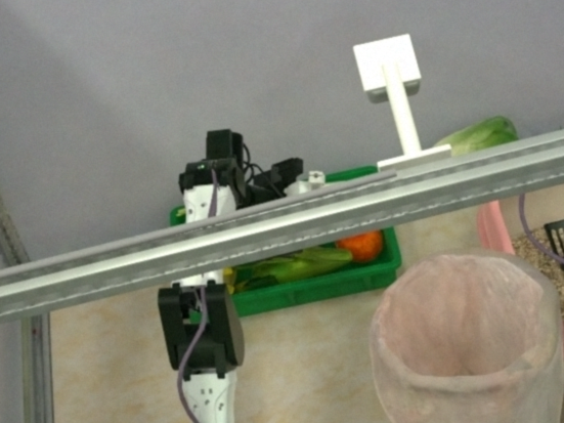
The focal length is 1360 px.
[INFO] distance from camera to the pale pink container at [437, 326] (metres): 1.91
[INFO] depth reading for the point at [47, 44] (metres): 2.15
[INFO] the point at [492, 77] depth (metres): 2.35
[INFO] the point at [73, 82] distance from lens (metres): 2.21
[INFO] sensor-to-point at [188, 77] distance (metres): 2.24
